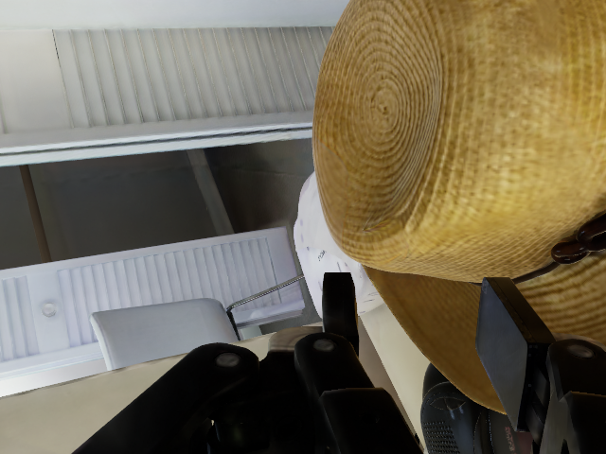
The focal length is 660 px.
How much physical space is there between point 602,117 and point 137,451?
21.6 cm

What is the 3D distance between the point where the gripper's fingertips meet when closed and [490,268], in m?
0.157

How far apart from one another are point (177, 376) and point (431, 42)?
0.191 metres

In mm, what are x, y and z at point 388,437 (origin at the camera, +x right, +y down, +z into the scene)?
(12, 30, 94)

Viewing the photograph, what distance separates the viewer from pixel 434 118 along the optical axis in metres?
0.263

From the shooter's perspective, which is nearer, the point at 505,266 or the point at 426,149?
the point at 426,149

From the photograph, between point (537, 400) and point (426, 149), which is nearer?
point (537, 400)

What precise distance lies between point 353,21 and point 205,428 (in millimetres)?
246

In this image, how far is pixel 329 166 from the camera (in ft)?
1.126

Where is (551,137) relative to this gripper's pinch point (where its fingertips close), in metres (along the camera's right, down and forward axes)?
(0.063, -0.055, 0.070)

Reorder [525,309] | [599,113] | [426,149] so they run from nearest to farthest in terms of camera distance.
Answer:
1. [525,309]
2. [599,113]
3. [426,149]

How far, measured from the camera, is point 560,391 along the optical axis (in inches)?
4.49

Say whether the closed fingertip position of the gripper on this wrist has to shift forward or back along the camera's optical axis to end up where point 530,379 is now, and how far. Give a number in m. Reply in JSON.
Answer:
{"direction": "back", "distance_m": 0.038}

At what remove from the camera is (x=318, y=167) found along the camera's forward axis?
353 millimetres

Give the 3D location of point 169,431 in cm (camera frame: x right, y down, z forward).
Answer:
(-2.1, 3.2, 10.1)

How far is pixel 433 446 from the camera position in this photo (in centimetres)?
43.0

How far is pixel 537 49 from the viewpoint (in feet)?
0.794

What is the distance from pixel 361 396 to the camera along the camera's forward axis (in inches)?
4.07

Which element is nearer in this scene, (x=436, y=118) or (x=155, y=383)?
(x=155, y=383)

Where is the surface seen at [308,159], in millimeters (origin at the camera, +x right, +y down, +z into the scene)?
(17, -220, 2133)

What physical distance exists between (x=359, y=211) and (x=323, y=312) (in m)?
0.178

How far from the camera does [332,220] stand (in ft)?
1.120

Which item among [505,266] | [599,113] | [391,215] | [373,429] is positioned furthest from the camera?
[505,266]

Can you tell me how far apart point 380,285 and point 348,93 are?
6.41 inches

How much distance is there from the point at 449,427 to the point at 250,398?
0.316 meters

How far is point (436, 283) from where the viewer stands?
16.95 inches

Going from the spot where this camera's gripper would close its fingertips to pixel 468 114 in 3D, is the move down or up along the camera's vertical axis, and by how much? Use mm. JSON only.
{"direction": "up", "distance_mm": 64}
